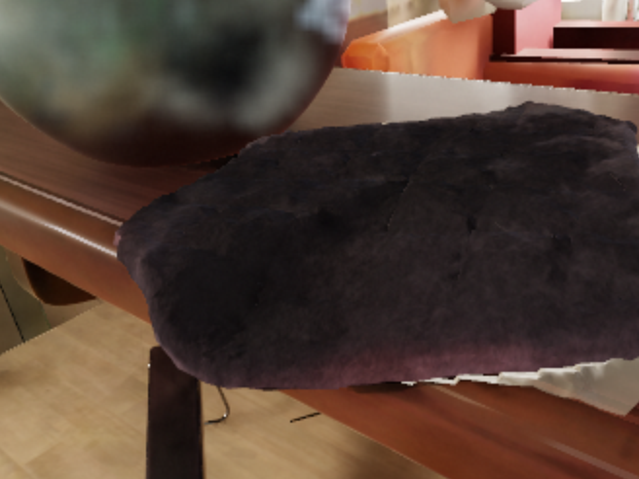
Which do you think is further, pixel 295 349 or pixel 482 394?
pixel 295 349

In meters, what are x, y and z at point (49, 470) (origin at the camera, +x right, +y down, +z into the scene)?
(-0.153, 0.133, 0.390)

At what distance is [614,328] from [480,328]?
0.111 feet

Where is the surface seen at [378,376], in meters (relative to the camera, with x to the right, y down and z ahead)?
(0.016, 0.037, 0.178)

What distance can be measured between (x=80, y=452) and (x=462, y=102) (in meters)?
0.31

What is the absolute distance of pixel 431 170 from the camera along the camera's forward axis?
0.25 meters

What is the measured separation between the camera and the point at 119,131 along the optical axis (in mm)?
305

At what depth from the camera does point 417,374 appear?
0.569 feet

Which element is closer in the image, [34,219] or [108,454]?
[34,219]

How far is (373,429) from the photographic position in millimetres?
201

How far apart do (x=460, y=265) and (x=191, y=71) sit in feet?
0.49

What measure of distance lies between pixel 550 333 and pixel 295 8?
192mm

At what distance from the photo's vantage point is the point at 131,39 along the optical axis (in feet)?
0.89

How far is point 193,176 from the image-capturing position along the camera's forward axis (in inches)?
13.03

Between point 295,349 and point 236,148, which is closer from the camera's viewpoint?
point 295,349

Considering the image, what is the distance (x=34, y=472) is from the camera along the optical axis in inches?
15.38

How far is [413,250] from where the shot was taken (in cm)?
20.9
